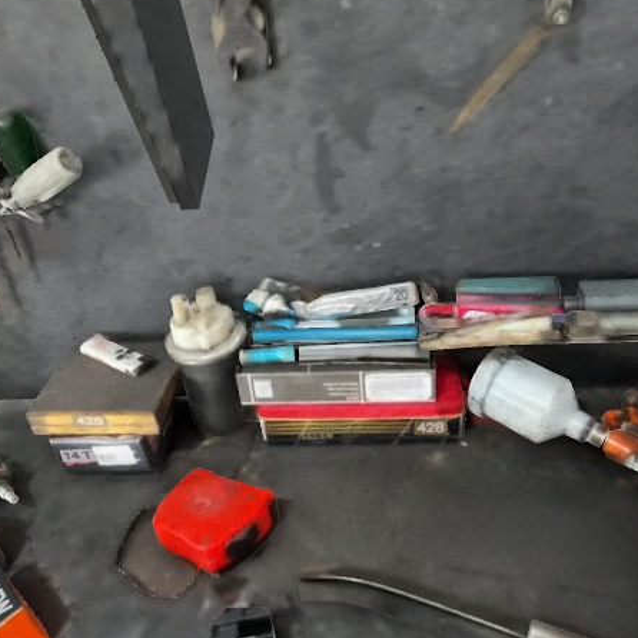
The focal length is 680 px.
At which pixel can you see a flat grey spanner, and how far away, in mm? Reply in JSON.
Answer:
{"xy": [245, 12], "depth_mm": 425}

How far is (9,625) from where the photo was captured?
406 millimetres

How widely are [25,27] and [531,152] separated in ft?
1.178

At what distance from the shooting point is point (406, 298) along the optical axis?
538mm

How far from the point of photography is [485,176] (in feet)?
1.637

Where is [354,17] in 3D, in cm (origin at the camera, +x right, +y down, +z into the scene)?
(2.2, -19.3, 44.3)

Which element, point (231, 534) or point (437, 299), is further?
point (437, 299)

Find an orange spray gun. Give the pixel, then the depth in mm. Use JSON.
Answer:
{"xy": [515, 396], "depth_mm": 534}

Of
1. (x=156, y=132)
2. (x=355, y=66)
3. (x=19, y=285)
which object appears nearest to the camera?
(x=156, y=132)

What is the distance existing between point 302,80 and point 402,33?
7.1cm

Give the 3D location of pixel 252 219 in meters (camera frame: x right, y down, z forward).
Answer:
(-0.052, -0.077, 0.529)

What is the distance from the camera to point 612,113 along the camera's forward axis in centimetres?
47.0

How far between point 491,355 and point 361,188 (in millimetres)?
166

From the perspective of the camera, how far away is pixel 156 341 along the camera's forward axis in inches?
23.80

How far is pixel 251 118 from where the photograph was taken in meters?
0.484

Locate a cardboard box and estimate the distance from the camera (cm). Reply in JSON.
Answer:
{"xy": [95, 409], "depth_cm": 52.6}

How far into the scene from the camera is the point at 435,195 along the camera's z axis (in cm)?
50.9

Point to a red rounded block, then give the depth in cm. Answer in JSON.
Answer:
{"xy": [222, 517], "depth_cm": 47.5}

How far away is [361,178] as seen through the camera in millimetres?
505

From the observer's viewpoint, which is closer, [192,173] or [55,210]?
[192,173]

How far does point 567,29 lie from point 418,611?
37.4cm
